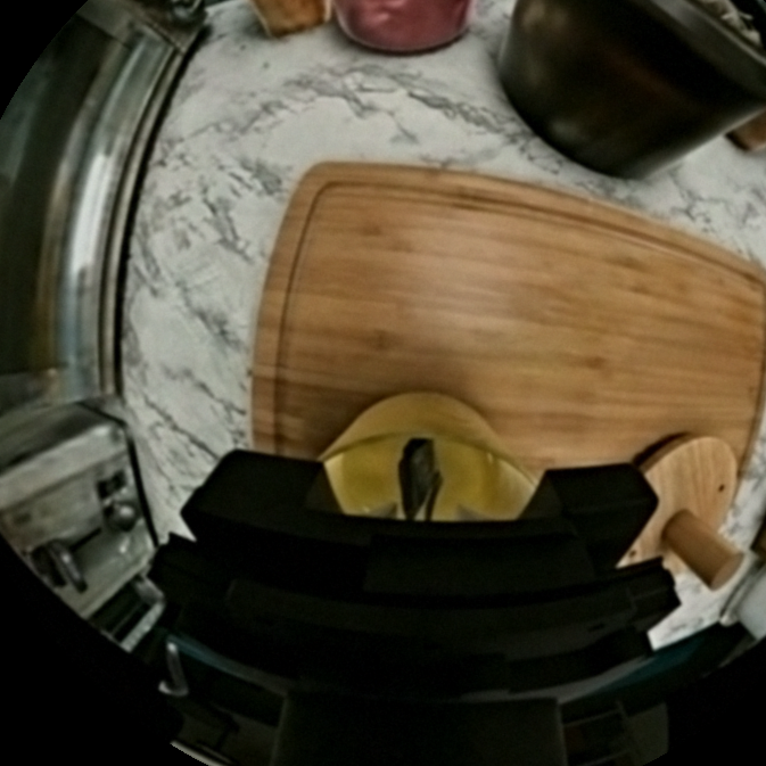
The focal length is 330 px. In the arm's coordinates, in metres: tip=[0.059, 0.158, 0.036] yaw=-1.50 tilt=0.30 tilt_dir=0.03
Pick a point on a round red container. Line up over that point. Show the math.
Round red container: pixel (418, 24)
Spot straight below the gripper: (426, 498)
Gap right in the image ≈ -0.017 m
Gap up in the image ≈ 0.296 m
Image right, in the arm's axes = (cos(yaw), sin(yaw)) = (cos(-1.50), sin(-1.50)) = (0.071, -0.997)
Image up, in the arm's axes = (-sin(yaw), cos(yaw)) = (0.997, 0.071)
Move = gap right · image right + gap up · image up = -0.017 · (0.071, -0.997) + 0.296 · (0.997, 0.071) = (0.294, 0.038) m
Target = tip + move = (0.059, 0.158) + (0.294, 0.038) = (0.353, 0.196) m
Length of the move = √(0.294² + 0.038²) = 0.296 m
Lined up to begin with (within 0.02 m)? 0.296 ≥ 0.02, so no
